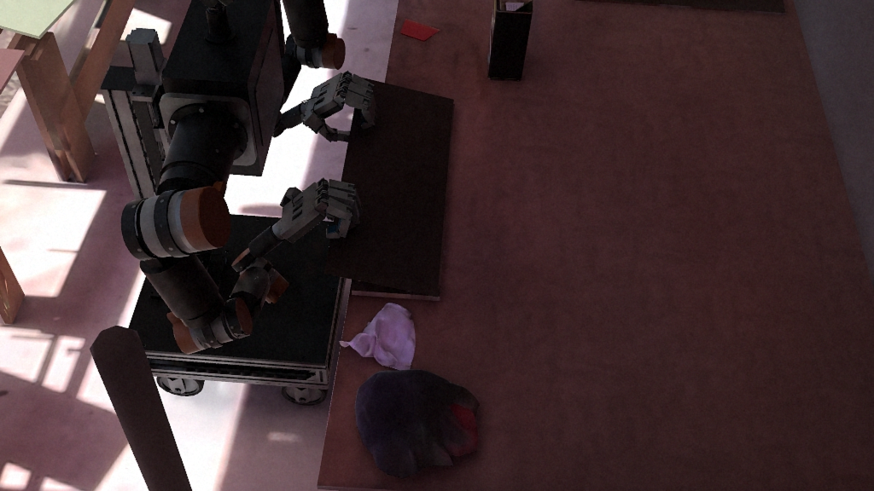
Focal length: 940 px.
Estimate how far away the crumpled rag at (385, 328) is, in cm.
213.9
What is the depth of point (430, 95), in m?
2.60
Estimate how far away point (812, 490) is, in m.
1.92
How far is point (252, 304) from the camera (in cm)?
210.6
